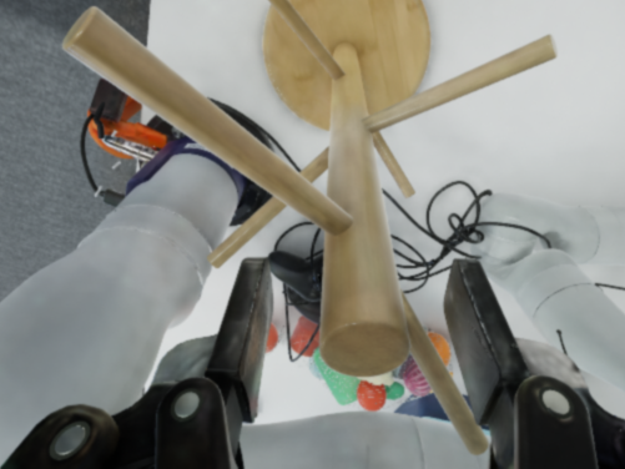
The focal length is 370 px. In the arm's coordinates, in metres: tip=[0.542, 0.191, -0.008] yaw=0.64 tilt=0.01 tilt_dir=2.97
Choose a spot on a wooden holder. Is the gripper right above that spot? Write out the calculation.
Wooden holder: pixel (339, 62)
Where the gripper would land: (355, 247)
Offset right in the image ≈ -0.005 m
Offset up in the image ≈ 0.010 m
Image right, in the arm's axes = (cos(yaw), sin(yaw)) = (cos(0.64), sin(0.64)) = (0.802, 0.597)
Image up, in the arm's axes = (-sin(yaw), cos(yaw)) = (-0.597, 0.802)
Move = offset right × image right + offset up × image up = -0.005 × (0.802, 0.597) + 0.010 × (-0.597, 0.802) = (-0.010, 0.005) m
Goal = tip + move = (0.542, 0.191) + (-0.010, 0.005) = (0.532, 0.196) m
Length of the move = √((-0.010)² + 0.005²) = 0.011 m
Lined up (within 0.02 m)? 0.011 < 0.02, so yes
